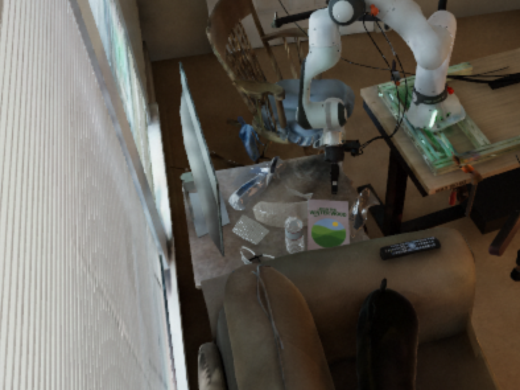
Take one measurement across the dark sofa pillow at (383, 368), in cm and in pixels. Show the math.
Actual size ≈ 17.7 cm
Opposite edges: (356, 368), (415, 370)
Size in pixels = sqrt((415 - 356)^2 + (370 - 368)^2) = 59 px
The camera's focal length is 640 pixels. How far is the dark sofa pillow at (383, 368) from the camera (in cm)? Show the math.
Depth = focal length * actual size / size in pixels = 640 * 17.7 / 59 = 192.0 cm
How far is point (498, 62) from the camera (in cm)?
274.4
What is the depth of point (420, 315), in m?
2.146
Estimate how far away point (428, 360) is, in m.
2.186
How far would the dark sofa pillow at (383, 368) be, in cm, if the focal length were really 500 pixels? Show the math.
Depth = focal length * actual size / size in pixels = 500 * 17.7 / 59 = 150.0 cm
